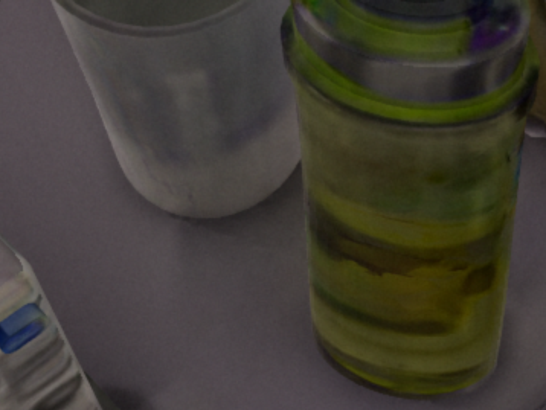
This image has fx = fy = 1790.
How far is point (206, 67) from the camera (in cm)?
62.5
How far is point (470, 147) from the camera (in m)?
0.54
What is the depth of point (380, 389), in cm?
69.9
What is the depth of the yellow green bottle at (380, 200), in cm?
61.9
